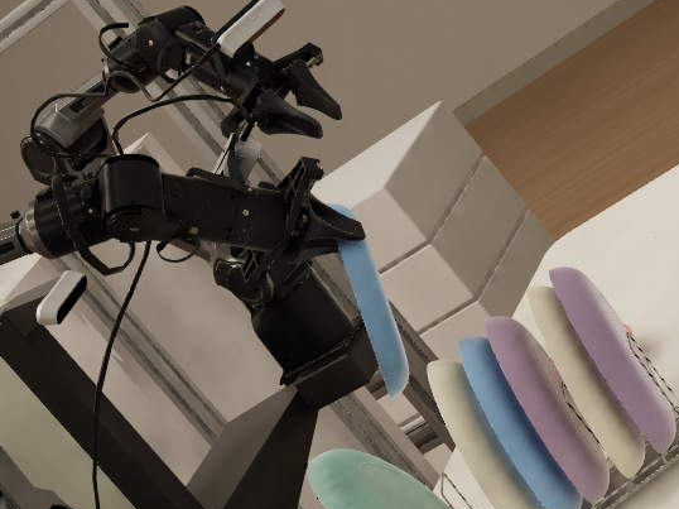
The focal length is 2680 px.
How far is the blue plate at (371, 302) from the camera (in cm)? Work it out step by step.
Physical size ≈ 15.7 cm
Edge pixels: (351, 241), (403, 390)
Size in pixels = √((403 - 351)² + (390 - 241)²) = 158 px
Depth = focal length × physical size / size in pixels = 2680 × 15.7 / 158 = 266.3 cm
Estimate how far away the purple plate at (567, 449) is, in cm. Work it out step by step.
Physical size ≈ 19.2 cm
Edge pixels: (499, 315), (601, 498)
Size in pixels = √((601 - 499)² + (498 - 315)²) = 210 px
Depth = focal length × physical size / size in pixels = 2680 × 19.2 / 210 = 245.0 cm
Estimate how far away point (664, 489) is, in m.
2.42
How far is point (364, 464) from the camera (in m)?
2.51
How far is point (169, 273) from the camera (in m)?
3.88
